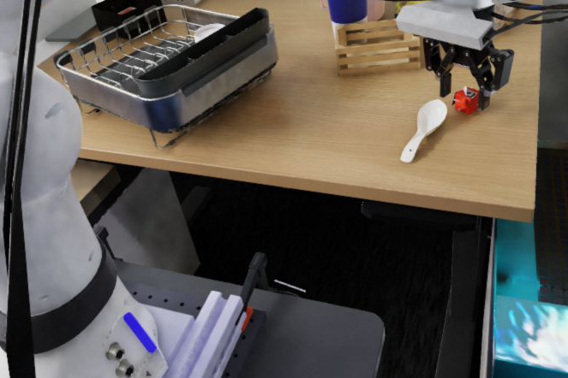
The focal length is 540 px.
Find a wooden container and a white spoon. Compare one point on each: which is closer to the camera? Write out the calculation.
Wooden container: at (385, 59), depth: about 103.7 cm
White spoon: at (425, 119), depth: about 89.1 cm
Depths: 89.1 < 103.7
Closer: white spoon
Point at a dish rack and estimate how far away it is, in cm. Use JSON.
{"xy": [120, 91], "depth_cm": 92.3}
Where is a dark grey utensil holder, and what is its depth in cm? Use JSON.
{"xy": [250, 29], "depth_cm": 96.9}
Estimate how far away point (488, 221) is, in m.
1.687
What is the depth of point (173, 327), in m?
0.632
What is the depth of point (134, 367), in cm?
57.6
